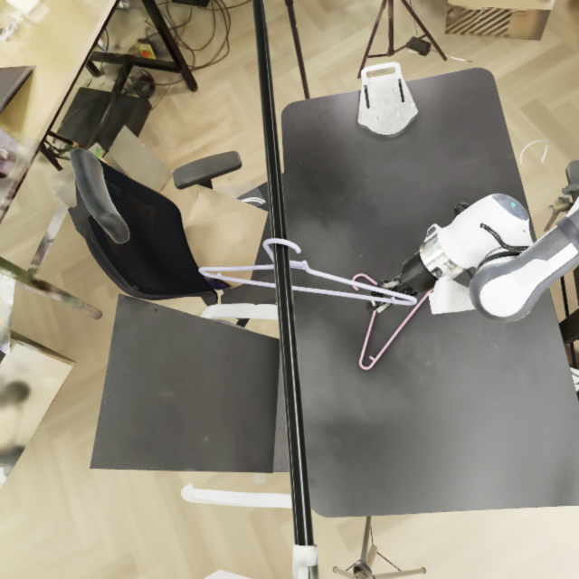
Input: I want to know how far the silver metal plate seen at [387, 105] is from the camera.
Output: 1.59 m
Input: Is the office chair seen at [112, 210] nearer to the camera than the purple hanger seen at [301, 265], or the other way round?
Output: the purple hanger
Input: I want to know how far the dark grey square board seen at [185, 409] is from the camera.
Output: 1.39 m
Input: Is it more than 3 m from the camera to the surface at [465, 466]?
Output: no
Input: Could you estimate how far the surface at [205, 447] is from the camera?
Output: 1.41 m
